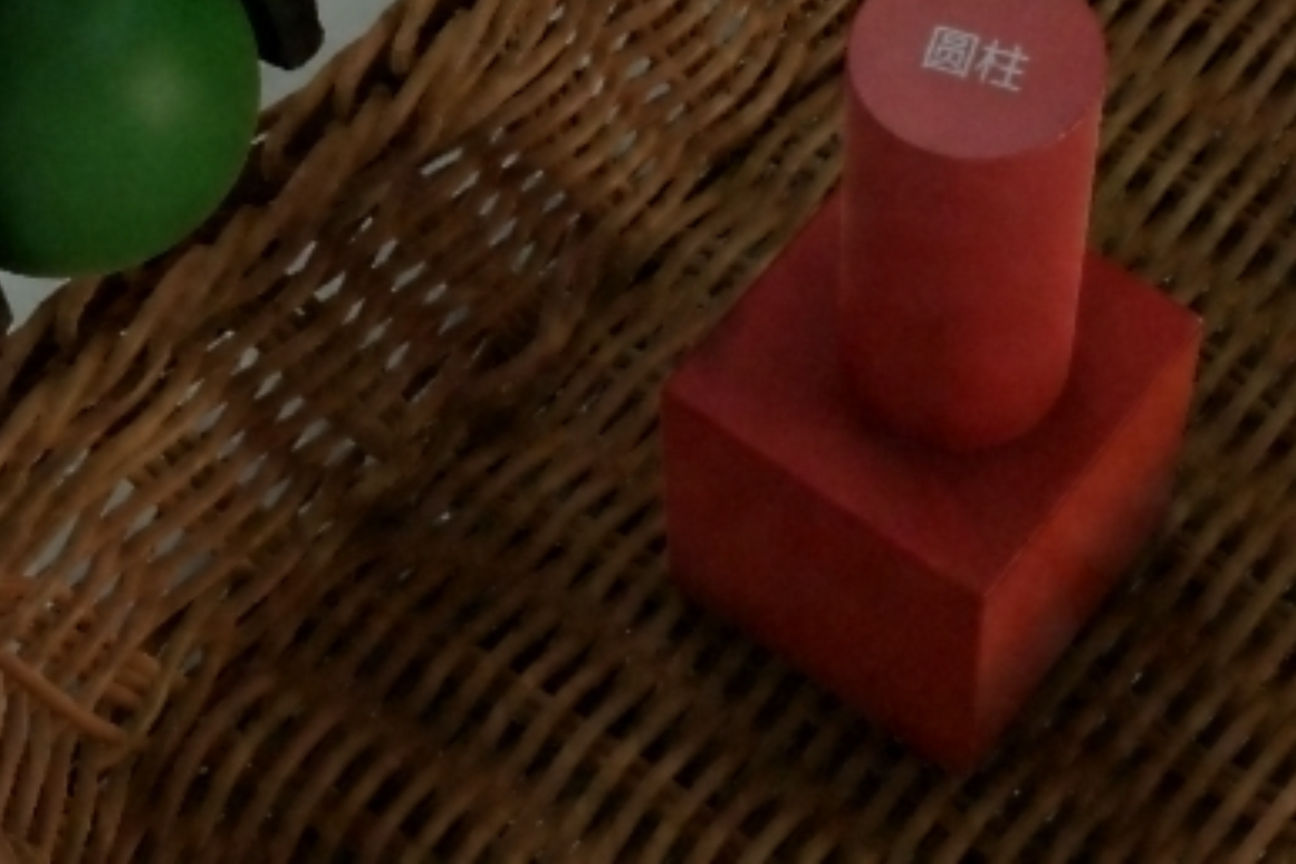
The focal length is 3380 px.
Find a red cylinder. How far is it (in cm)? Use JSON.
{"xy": [925, 82], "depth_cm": 36.6}
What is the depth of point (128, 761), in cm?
43.5
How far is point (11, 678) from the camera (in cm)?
41.9
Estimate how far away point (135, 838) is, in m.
0.430
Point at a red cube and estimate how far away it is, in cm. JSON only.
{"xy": [1046, 514], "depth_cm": 40.3}
